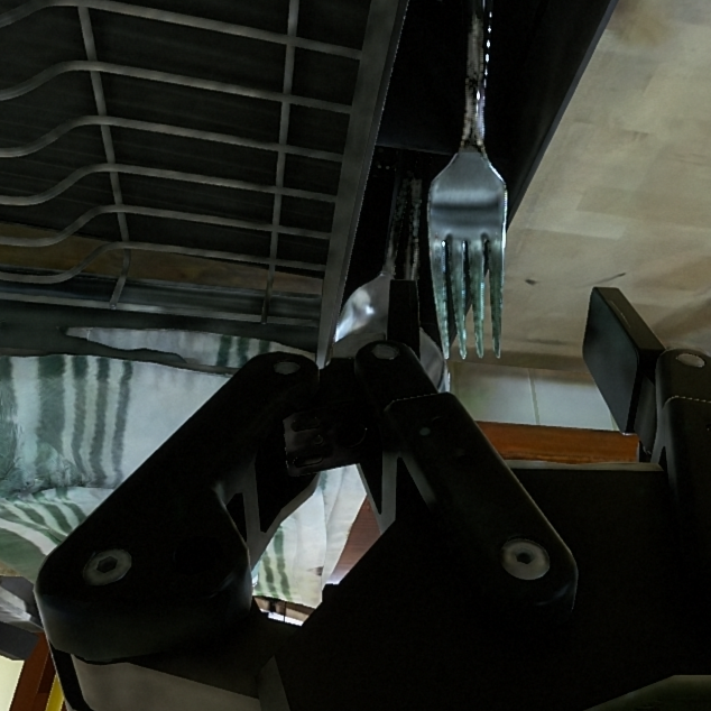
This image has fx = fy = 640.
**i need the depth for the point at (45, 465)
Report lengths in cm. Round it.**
Its depth is about 39 cm.

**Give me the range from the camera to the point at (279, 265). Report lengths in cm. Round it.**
It's roughly 40 cm from the lens.

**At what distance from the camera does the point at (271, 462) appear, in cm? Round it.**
Around 13 cm.

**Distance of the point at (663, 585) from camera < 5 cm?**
no

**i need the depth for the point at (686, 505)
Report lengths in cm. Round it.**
It's about 8 cm away.

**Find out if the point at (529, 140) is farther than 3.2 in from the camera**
yes

